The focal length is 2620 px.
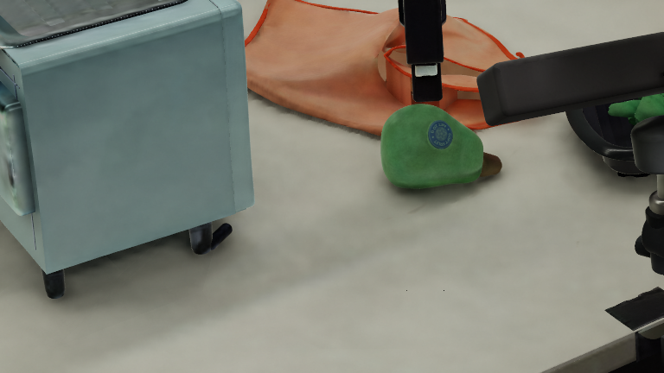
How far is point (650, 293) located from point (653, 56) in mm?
519

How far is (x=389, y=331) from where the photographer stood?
1882 mm

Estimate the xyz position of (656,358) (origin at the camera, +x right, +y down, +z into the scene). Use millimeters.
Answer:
(393, 209, 3166)

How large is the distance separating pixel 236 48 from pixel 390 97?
277 mm

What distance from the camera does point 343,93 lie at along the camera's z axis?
2.14m

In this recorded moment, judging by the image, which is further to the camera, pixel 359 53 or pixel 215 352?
pixel 359 53

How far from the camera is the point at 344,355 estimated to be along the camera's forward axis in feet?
6.10

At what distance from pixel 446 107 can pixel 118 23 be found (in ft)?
1.22

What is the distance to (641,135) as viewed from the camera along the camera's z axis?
4.689ft

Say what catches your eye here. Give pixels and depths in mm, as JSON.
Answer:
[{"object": "light blue toaster oven", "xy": [169, 81], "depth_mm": 1881}, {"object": "green plush toy", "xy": [407, 142], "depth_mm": 2008}]

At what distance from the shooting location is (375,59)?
7.019 feet

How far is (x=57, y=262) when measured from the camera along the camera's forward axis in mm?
1907

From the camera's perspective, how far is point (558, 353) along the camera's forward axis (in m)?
1.85

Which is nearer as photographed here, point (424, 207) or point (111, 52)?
point (111, 52)

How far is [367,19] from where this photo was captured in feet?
7.32

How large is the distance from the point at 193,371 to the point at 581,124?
1.305ft

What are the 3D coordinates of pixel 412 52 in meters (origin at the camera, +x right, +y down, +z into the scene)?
(0.059, -0.098, 1.901)

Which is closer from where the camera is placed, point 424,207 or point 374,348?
point 374,348
